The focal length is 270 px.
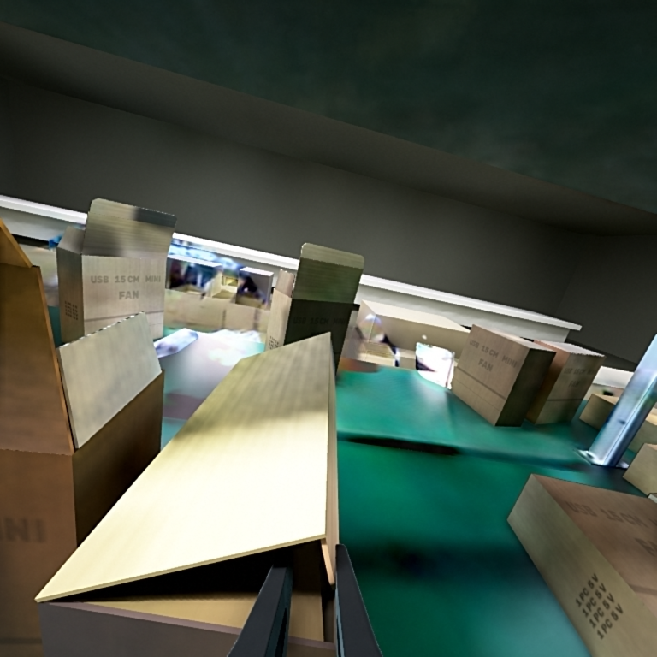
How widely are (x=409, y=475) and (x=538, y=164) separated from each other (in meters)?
0.556

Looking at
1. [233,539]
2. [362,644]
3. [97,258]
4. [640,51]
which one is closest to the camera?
[362,644]

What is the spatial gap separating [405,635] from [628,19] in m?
0.550

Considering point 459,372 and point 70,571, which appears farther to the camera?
point 459,372

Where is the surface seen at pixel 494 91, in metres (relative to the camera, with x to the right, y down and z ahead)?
(0.176, -0.250, 0.286)

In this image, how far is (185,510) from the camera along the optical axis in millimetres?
99

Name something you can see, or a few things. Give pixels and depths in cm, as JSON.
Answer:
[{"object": "grey metal post", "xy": [614, 447], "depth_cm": 64.1}, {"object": "tall brown box", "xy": [511, 365], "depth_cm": 70.6}]

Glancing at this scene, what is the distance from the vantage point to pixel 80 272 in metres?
0.584

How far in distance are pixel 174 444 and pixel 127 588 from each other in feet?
0.208

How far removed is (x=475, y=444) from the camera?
0.629 meters

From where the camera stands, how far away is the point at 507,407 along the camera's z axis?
719 millimetres

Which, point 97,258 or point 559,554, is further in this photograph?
point 97,258

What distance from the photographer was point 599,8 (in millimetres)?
185

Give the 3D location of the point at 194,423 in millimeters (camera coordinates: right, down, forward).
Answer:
(-81, 58, 164)

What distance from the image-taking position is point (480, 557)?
371 mm

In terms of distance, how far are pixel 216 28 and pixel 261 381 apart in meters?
0.374

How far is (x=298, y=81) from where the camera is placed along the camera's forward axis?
0.347 metres

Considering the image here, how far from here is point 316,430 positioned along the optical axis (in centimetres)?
11.9
